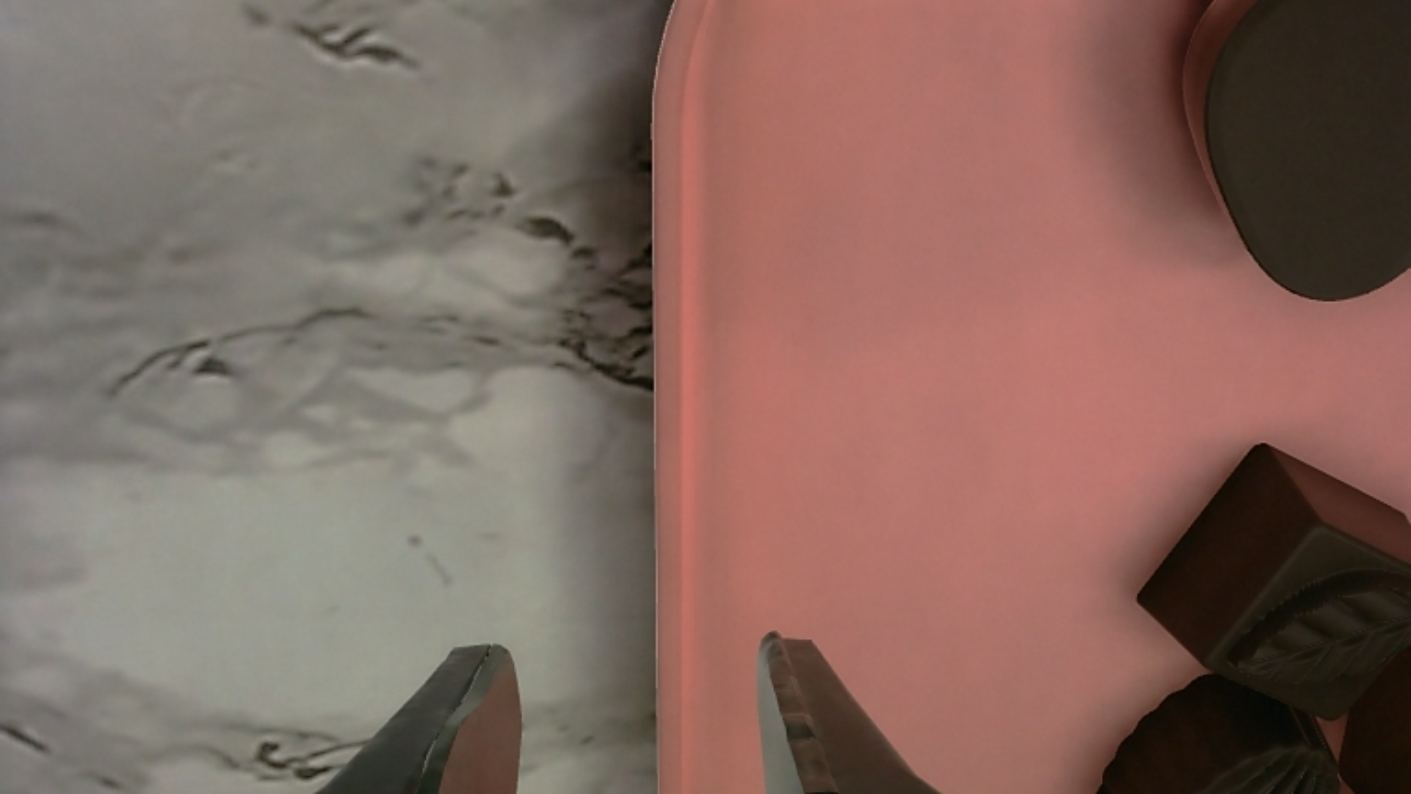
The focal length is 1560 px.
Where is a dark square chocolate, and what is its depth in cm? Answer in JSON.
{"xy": [1270, 543], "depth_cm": 18.8}
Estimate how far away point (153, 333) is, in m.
0.172
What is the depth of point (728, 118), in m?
0.166
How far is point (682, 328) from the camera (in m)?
0.164
